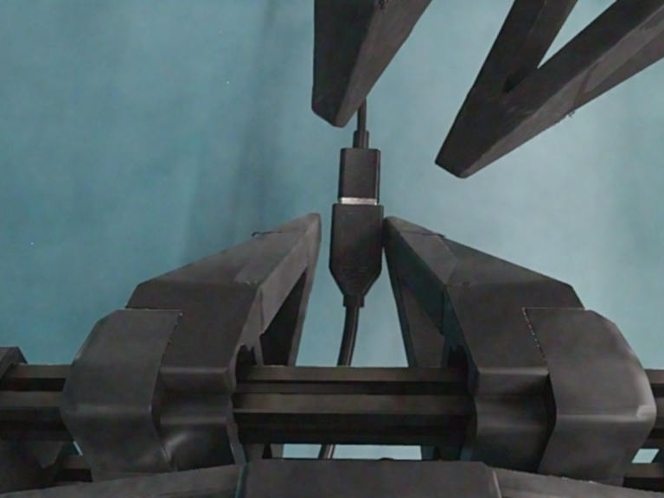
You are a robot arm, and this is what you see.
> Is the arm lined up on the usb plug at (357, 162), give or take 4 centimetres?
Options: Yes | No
Yes
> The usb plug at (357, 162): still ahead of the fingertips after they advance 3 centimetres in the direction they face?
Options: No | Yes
No
